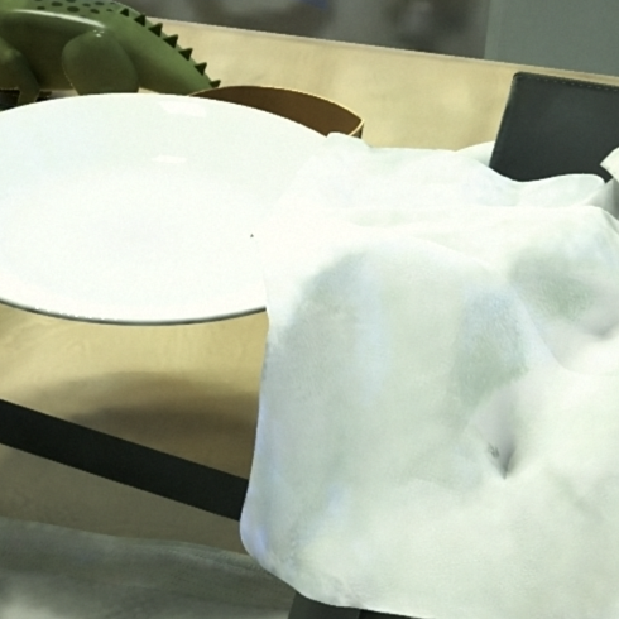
lens-to-white towel at (466,462) distance ... 82.4 centimeters
the spot at pixel (423,303) distance from viewpoint ... 83.5 centimeters
the spot at pixel (402,345) z-depth ... 82.9 centimeters
camera range to the spot at pixel (432,183) ... 98.2 centimeters
the white towel at (466,462) distance from the spot at pixel (228,236) ... 37.7 centimeters
